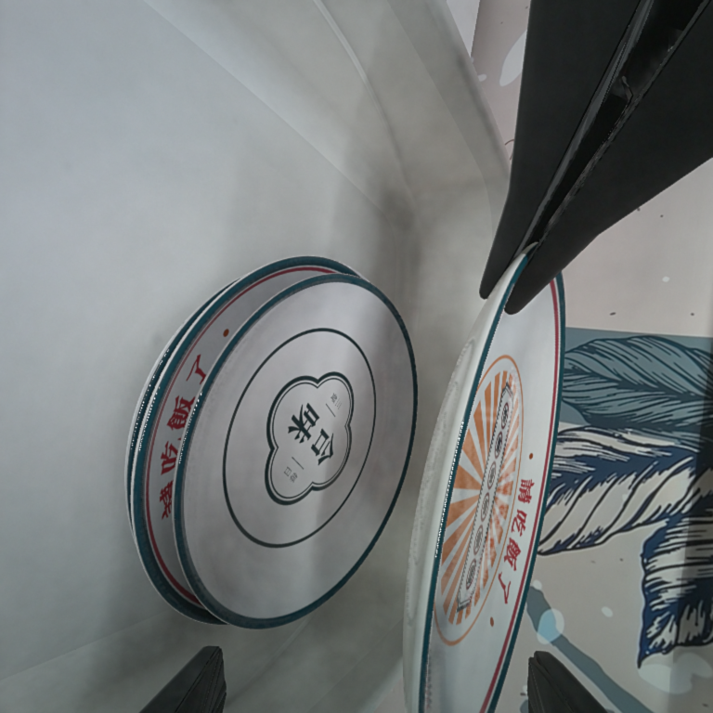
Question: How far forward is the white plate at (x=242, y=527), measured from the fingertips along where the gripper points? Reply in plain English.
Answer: The white plate at (x=242, y=527): 0.090 m.

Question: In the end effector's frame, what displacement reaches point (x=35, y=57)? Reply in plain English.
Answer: 0.112 m to the left, 0.151 m up and 0.081 m forward, gripper frame.

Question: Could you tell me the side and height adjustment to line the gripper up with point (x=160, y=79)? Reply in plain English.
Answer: Roughly 0.089 m to the left and 0.159 m up.

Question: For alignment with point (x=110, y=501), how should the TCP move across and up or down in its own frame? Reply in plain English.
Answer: In the gripper's own frame, pointing the fingers straight at point (x=110, y=501) calls for a shift of 0.109 m to the left and 0.012 m down.

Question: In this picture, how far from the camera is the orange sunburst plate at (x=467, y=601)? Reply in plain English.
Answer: About 0.153 m from the camera.

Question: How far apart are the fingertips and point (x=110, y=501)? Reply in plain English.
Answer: 0.135 m.

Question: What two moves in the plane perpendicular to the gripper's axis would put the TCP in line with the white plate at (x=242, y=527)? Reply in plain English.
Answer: To center the white plate at (x=242, y=527) on the tool axis, the gripper moves 0.059 m to the left and 0.033 m down.

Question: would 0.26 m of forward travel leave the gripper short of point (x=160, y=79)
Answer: no

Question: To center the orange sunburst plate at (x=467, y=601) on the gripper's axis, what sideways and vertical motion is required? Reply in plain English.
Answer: To center the orange sunburst plate at (x=467, y=601) on the tool axis, the gripper moves 0.038 m to the right and 0.042 m down.

